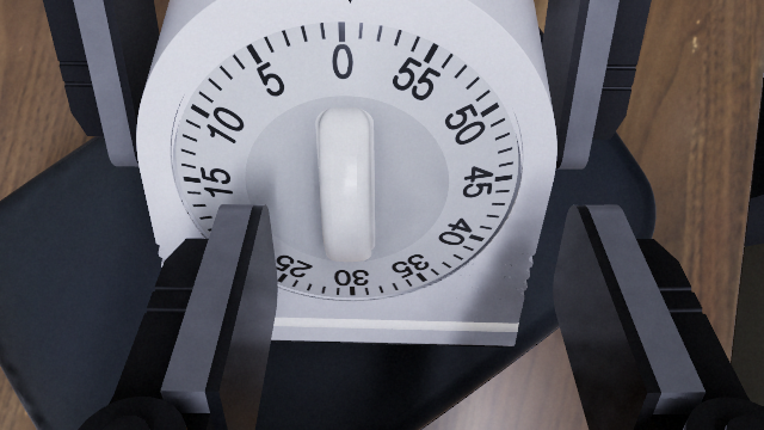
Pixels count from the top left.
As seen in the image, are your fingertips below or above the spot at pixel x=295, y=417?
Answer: above
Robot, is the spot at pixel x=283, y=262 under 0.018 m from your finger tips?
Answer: no
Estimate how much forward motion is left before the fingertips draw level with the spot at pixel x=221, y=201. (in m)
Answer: 0.023
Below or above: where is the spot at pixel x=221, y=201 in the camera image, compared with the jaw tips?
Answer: above
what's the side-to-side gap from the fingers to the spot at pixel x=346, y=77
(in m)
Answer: left: 0.011
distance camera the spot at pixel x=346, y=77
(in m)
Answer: 0.115
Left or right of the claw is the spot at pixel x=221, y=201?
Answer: left
